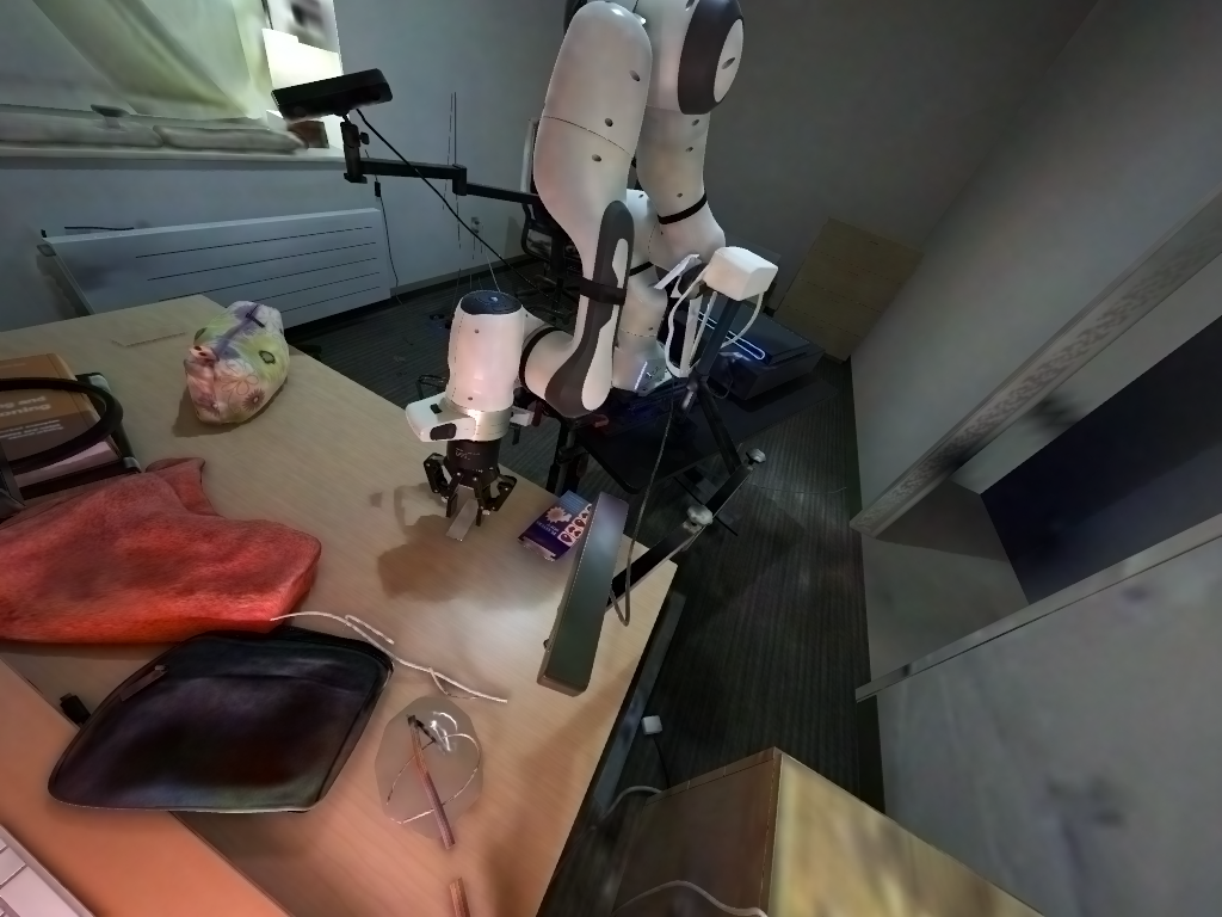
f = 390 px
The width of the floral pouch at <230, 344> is 6.8 inches.
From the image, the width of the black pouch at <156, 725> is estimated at 6.8 inches.
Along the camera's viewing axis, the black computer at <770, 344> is 46.3 inches out.
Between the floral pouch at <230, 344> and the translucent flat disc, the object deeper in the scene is the floral pouch.
